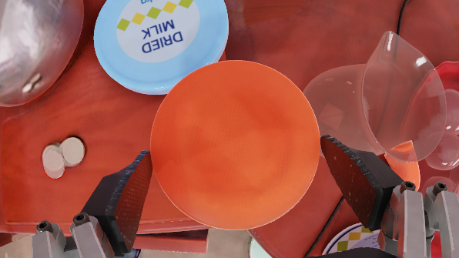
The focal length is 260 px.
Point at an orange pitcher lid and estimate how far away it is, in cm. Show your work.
Location: (232, 118)
Opposite edges: (174, 205), (295, 84)
Size in the image = √((295 - 174)² + (205 - 84)²) = 171 px
Real size ≈ 8.6 cm
Depth = focal length · real size / size in the image = 260 · 8.6 / 171 = 13.1 cm
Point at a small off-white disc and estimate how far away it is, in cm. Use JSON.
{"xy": [72, 155], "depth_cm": 21.3}
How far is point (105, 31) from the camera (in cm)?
19.9
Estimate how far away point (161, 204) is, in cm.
21.0
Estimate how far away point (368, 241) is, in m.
0.279
